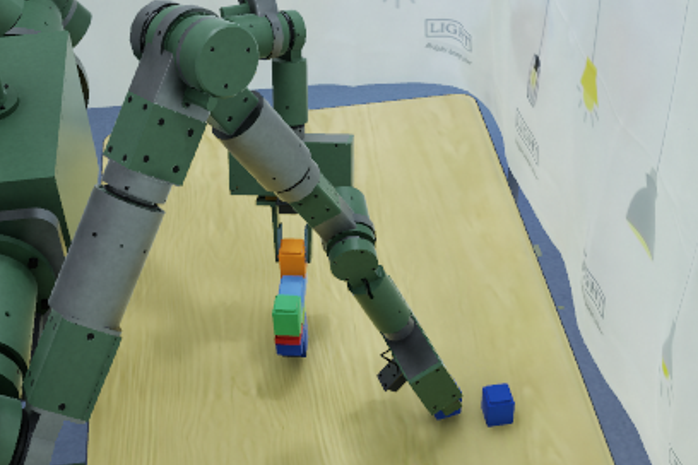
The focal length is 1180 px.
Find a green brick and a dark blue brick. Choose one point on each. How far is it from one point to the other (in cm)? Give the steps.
Green brick: pixel (291, 305), depth ≈ 144.9 cm
Dark blue brick: pixel (491, 407), depth ≈ 141.7 cm
Difference in the image plane ≈ 27.0 cm
Depth difference = 144.9 − 141.7 = 3.2 cm
Total distance = √(difference in the image plane² + depth difference²) = √(27.0² + 3.2²) = 27.2 cm
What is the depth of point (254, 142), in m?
1.114
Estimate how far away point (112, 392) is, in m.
1.522
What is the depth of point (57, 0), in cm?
157.1
